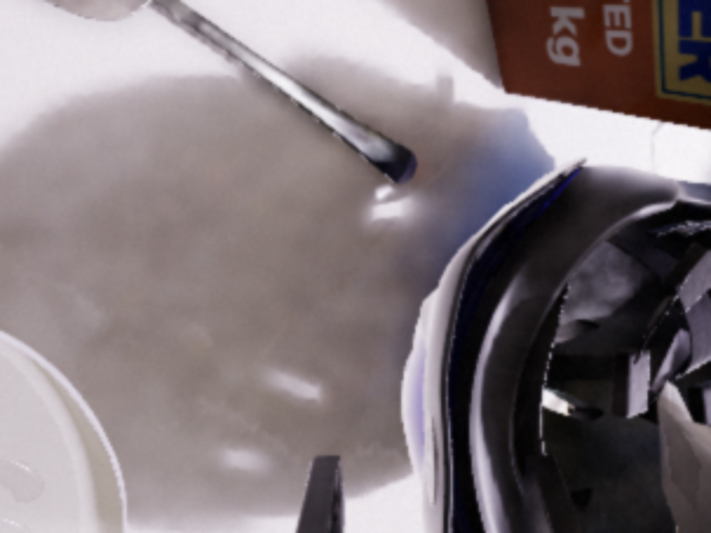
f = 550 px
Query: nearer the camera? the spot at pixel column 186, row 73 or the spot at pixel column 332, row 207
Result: The spot at pixel column 186, row 73 is the nearer one.
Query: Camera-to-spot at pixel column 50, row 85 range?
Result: Around 6.6 inches.
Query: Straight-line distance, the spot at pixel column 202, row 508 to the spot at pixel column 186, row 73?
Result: About 7.2 inches apart.
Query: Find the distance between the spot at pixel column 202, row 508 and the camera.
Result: I'd say 10.2 inches.
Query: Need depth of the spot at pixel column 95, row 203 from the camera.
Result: Roughly 7.3 inches from the viewpoint.
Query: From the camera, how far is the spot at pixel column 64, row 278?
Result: Approximately 7.5 inches.
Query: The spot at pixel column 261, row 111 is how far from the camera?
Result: Approximately 8.1 inches.
